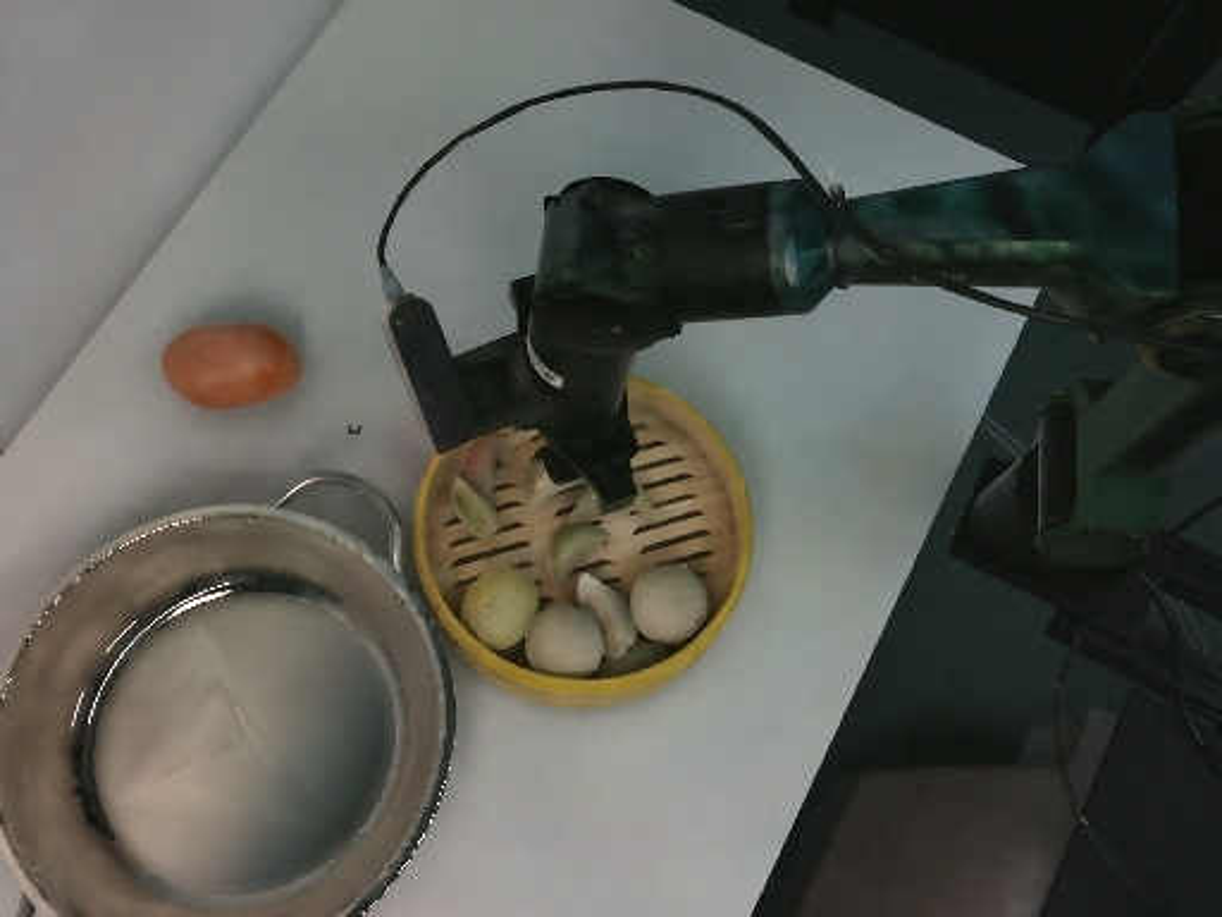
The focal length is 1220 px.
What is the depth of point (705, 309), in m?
0.52
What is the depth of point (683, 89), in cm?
57.4
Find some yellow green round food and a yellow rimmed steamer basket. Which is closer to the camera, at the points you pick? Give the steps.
Yellow green round food: pixel (492, 614), depth: about 76.4 cm
Yellow rimmed steamer basket: pixel (676, 428), depth: about 85.6 cm
Comparison: 76.4 < 85.6
Answer: yellow green round food
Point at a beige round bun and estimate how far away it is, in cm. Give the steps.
Pixel: (671, 602)
Opposite edges: (641, 632), (696, 576)
Size in the image = sqrt((696 - 641)^2 + (632 - 576)^2) = 78 px
Actual size: about 5.1 cm
Depth = focal length * actual size / size in the image = 1220 * 5.1 / 78 = 79.8 cm
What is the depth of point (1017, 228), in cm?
46.6
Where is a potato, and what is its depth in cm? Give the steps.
Pixel: (213, 373)
Opposite edges: (162, 366), (303, 366)
Size in the image = 303 - 162 = 141 px
Actual size: about 9.3 cm
Depth = focal length * actual size / size in the image = 1220 * 9.3 / 141 = 80.5 cm
